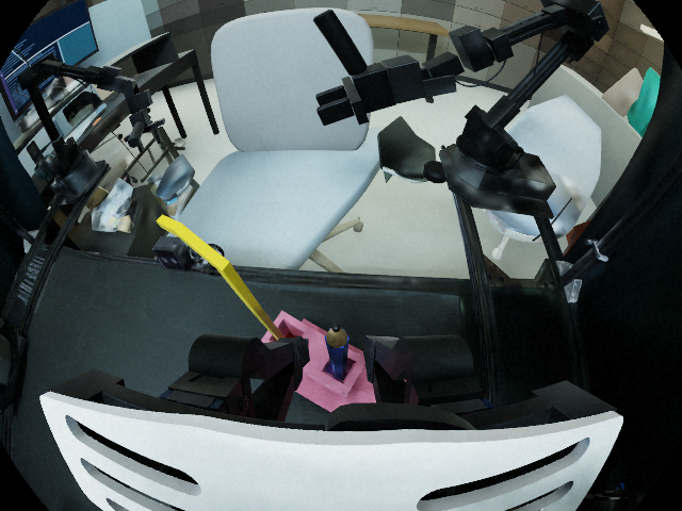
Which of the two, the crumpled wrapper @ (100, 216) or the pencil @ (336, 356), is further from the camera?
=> The crumpled wrapper.
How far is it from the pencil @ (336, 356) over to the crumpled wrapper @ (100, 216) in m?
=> ~1.010 meters.
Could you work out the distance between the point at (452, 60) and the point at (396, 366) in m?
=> ~0.325 meters.
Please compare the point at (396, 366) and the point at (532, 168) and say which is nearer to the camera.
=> The point at (396, 366).
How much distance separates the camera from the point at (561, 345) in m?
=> ~0.282 meters.
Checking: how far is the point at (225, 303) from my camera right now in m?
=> ~0.326 meters.
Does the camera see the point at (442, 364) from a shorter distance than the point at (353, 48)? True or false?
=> True.
